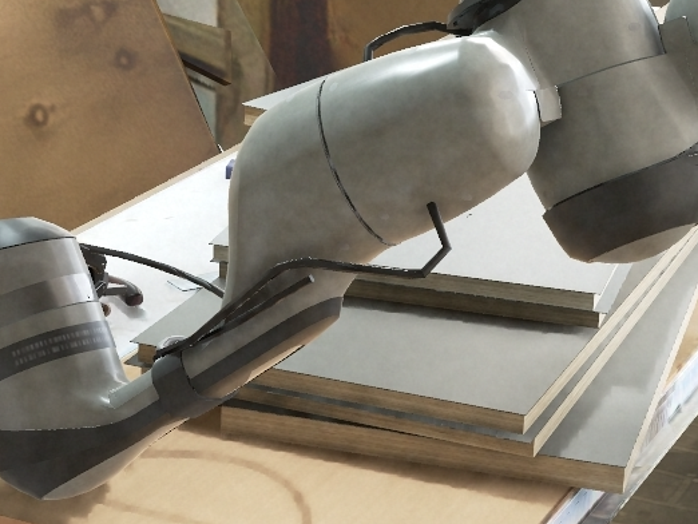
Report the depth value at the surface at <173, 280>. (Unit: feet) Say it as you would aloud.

Six feet

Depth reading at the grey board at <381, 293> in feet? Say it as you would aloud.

Six feet

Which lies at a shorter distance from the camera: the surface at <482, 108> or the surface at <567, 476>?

The surface at <482, 108>

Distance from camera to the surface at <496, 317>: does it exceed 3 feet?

Yes

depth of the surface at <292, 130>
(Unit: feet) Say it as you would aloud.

Four feet

